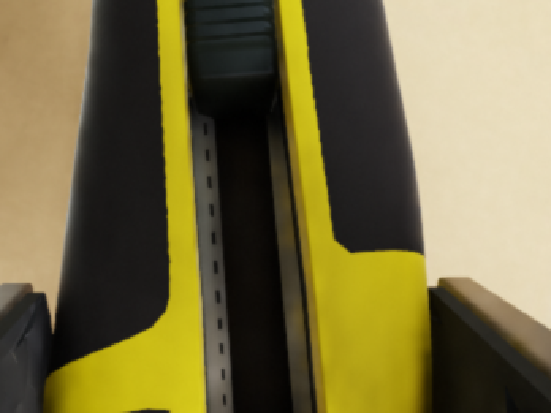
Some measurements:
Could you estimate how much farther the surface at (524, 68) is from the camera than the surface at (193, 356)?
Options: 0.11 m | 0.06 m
0.11 m
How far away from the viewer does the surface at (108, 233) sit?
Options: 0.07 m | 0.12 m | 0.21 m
0.07 m
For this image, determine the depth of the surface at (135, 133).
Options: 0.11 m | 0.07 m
0.07 m
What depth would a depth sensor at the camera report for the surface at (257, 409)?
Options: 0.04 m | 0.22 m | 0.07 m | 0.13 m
0.07 m
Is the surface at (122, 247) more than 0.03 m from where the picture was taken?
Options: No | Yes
Yes
